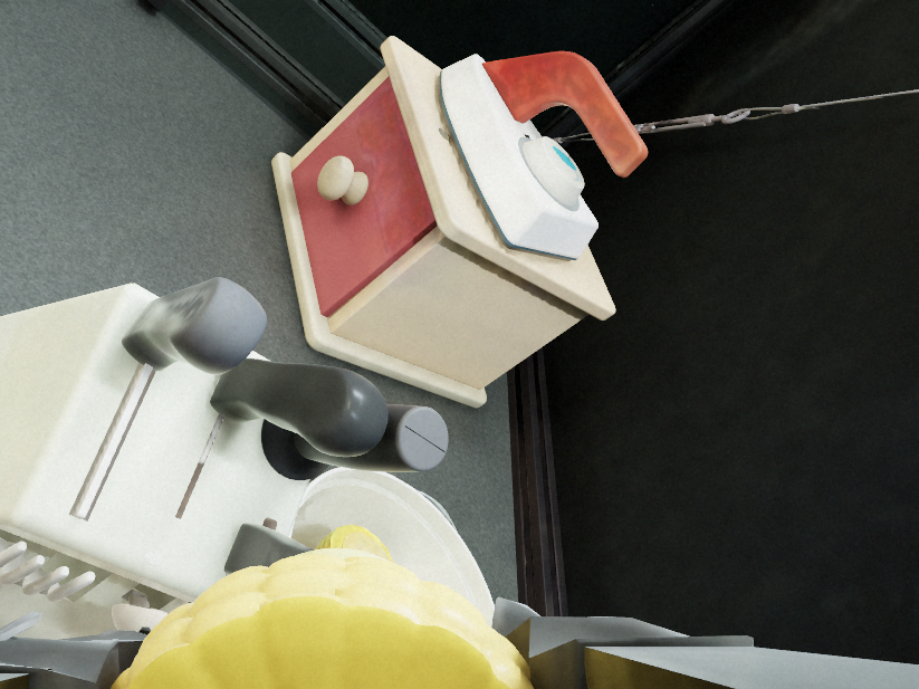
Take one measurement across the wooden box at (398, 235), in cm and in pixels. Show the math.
Physical span ≈ 18.6 cm
Endpoints: (315, 135), (510, 368)
Apparent span = √((510 − 315)² + (368 − 135)²) = 304 px
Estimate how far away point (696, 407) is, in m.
0.52
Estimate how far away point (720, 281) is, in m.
0.57
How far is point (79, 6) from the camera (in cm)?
52.2
